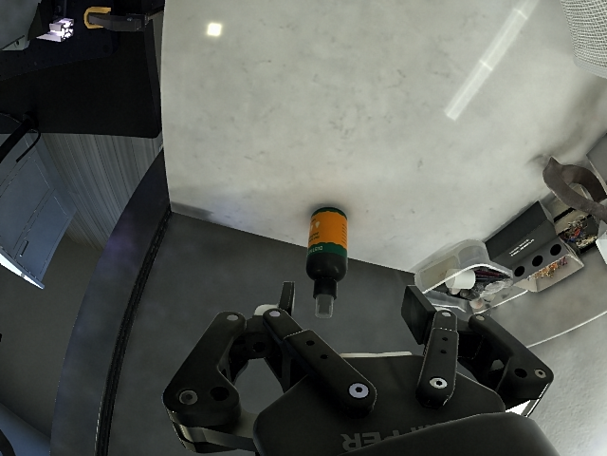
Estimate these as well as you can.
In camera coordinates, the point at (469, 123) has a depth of 19.2cm.
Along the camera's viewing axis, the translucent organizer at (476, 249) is 31.9cm out.
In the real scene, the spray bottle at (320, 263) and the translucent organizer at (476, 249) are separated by 23.9cm, point to point.
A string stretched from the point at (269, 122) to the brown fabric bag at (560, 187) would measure 31.7cm.
